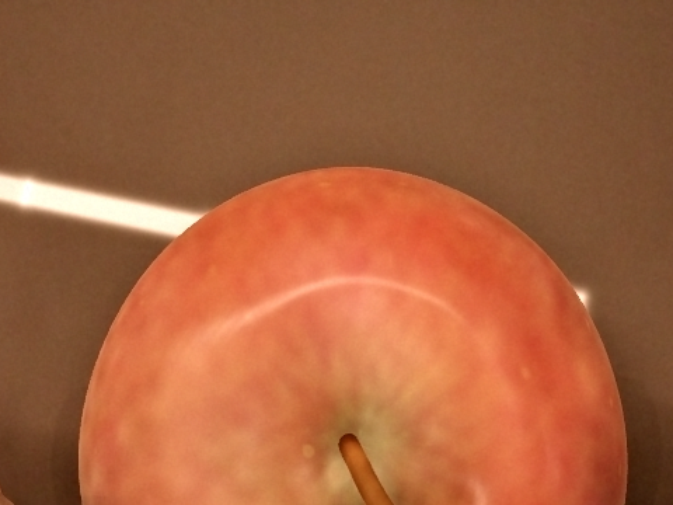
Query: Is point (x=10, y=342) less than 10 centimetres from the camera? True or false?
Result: False.
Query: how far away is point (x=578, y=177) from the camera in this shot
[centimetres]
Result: 19.3 centimetres.
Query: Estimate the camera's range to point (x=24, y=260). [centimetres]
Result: 19.3 centimetres.
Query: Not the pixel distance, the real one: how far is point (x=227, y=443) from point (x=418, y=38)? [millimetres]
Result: 109 millimetres.
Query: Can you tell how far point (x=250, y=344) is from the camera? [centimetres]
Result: 11.8 centimetres.
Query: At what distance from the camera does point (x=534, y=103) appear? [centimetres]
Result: 19.6 centimetres.
